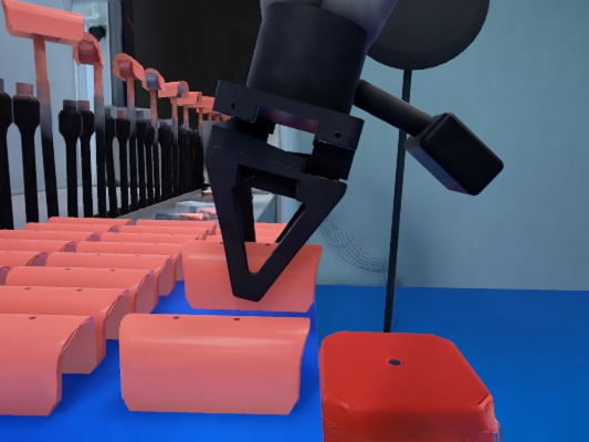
- farther from viewpoint the black conveyor at (144, 129) vs the salmon-pink shell at (39, 21): the black conveyor
- depth at the spot at pixel (122, 146): 68 cm
- range the black conveyor at (144, 129) to the salmon-pink shell at (39, 21): 30 cm
- farther target (the spot at pixel (327, 126), the spot at pixel (139, 202)): the spot at pixel (139, 202)
